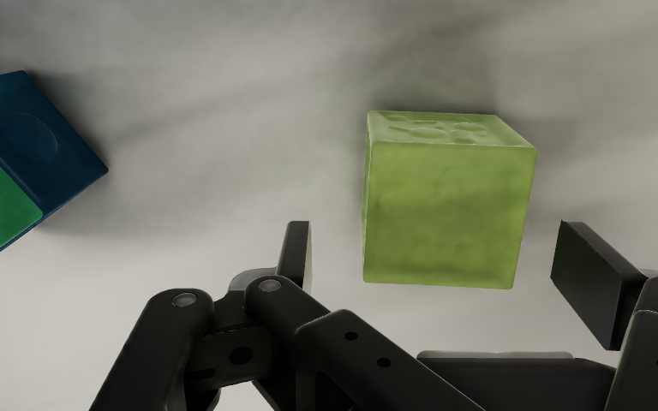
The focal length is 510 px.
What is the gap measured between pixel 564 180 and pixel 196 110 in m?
0.16

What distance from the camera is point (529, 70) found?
20.6cm

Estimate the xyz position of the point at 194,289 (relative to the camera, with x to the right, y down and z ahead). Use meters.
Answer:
(-0.030, 0.019, 0.113)

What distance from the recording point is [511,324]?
25.3 cm

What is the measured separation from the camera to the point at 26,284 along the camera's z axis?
0.839ft

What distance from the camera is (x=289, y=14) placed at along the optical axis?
0.661 ft

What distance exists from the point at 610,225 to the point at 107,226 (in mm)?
233

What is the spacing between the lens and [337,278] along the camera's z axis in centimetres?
24.7

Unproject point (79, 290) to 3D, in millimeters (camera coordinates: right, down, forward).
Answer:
(-126, 43, 256)

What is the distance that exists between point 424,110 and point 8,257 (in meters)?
0.21

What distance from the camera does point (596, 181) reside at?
8.76 inches

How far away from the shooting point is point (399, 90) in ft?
0.69

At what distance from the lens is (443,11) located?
19.9cm

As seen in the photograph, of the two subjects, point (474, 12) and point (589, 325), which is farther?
point (474, 12)

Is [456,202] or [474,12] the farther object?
[474,12]

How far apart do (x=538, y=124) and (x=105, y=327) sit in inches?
9.13

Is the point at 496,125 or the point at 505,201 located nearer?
the point at 505,201
